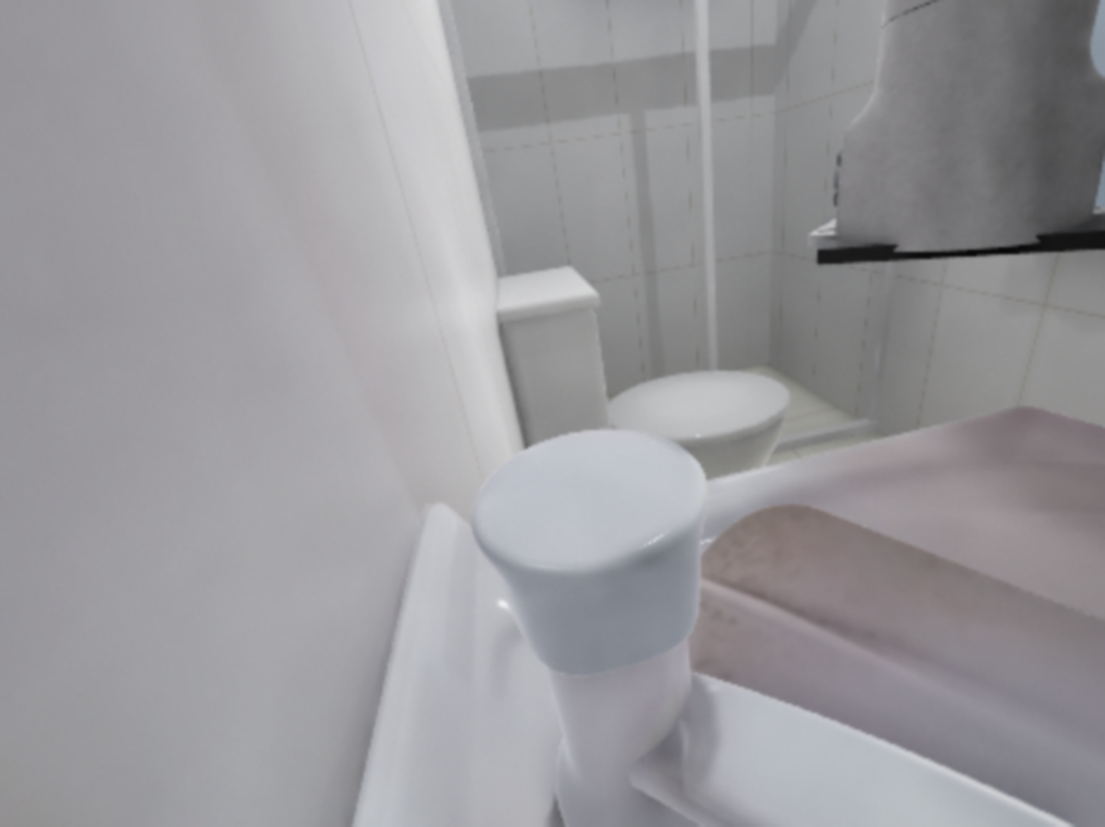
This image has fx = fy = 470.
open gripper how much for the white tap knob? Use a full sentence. To fit around the white tap knob, the fingers should spread 34 mm.
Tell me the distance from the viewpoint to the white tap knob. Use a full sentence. The z-distance from the camera to the white tap knob is 65 mm.
